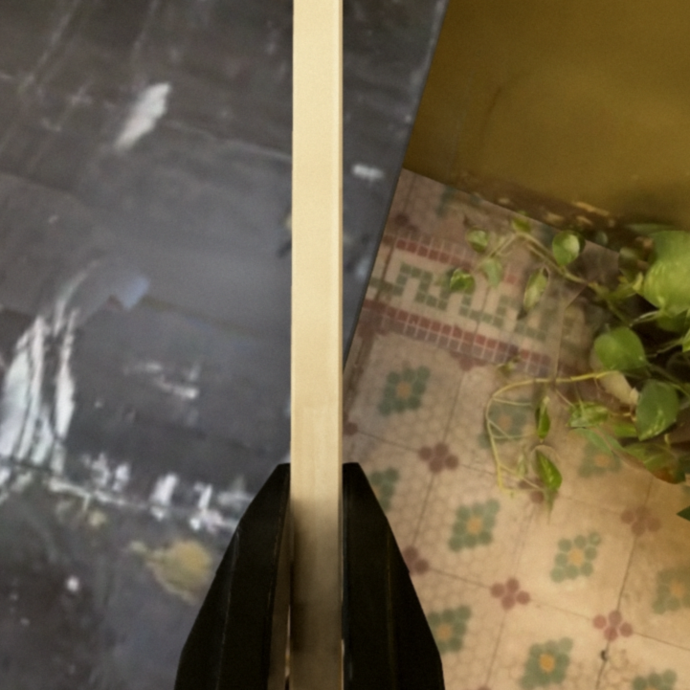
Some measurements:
What is the distance between the camera and the spot at pixel (340, 126)? [centimetres] Answer in a sentence.
The spot at pixel (340, 126) appears at a camera distance of 11.3 cm.
Camera-to-spot at pixel (215, 597) range? [centimetres] Answer in a sentence.
Along the camera's viewing axis, the spot at pixel (215, 597) is 9.4 cm out.
Are the camera and the spot at pixel (238, 656) less than 4 cm apart? Answer yes or no.
no
